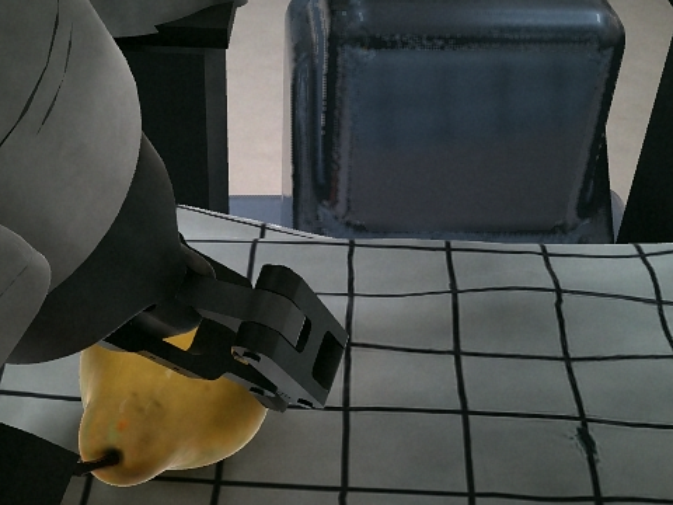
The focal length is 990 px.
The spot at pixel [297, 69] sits 30.5 inches from the camera.
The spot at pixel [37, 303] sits 7.8 inches from the camera.
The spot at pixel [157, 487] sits 14.5 inches from the camera.
